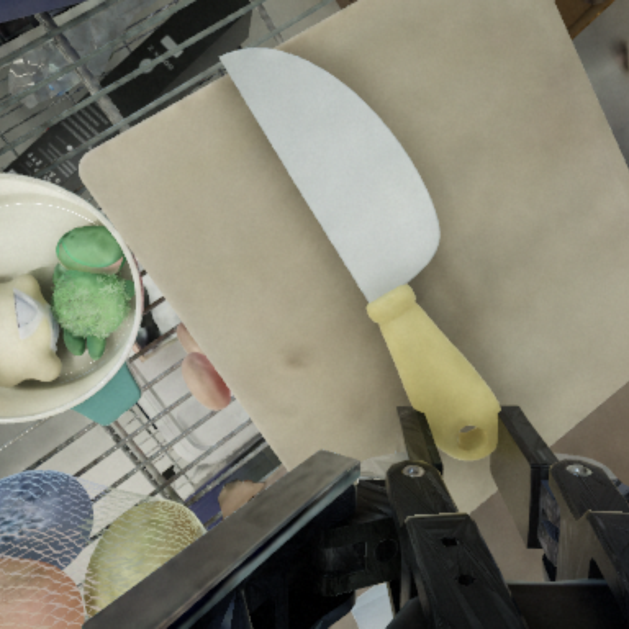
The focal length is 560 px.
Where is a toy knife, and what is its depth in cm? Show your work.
Location: (295, 118)
Opposite edges: (282, 50), (497, 438)
Size in the image = √((497 - 282)² + (438 - 50)²) = 444 px
Actual size ≈ 11.6 cm
Distance = focal length × actual size / size in the image = 560 × 11.6 / 444 = 14.6 cm
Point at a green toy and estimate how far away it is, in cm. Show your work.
Location: (107, 298)
Opposite edges: (86, 343), (101, 226)
Size in the image = √((101 - 86)² + (343 - 226)²) = 118 px
Actual size ≈ 7.0 cm
Distance = focal length × actual size / size in the image = 560 × 7.0 / 118 = 33.2 cm
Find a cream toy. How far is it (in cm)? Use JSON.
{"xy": [10, 349], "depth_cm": 30.8}
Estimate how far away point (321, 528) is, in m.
0.106
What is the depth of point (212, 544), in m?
0.090
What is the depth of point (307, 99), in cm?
14.3
